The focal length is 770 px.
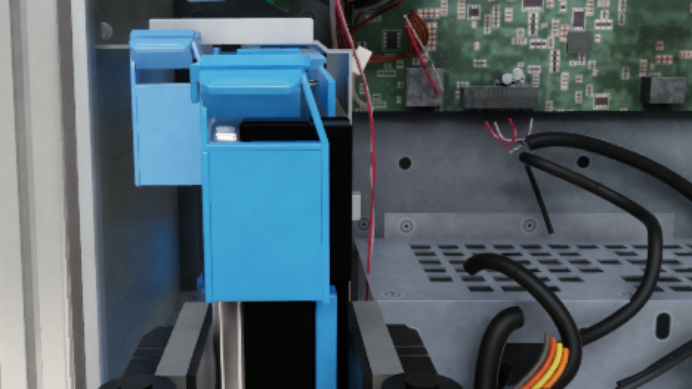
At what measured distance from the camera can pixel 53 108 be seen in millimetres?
360

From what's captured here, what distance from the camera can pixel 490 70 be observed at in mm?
344

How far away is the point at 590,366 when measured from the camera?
0.287 meters

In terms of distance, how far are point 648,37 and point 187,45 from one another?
23.3cm

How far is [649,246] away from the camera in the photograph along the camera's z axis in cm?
28.8

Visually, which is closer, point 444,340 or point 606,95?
point 444,340

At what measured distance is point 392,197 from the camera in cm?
36.4

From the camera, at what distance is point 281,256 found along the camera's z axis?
0.127 metres

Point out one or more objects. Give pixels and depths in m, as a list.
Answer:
- blue drive caddy [305, 206]: 0.125 m
- cable [572, 354]: 0.248 m

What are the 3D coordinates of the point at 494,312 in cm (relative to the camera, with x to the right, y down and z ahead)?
(5.2, 4.2, 28.1)

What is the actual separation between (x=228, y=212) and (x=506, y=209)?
26.2cm

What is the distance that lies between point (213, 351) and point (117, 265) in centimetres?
10.5

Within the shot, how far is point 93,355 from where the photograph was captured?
0.202m

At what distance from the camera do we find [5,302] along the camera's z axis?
377 mm

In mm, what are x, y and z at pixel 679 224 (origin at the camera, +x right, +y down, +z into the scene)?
(156, 14, 376)

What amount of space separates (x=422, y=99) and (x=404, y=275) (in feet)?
0.256

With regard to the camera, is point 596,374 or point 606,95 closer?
point 596,374
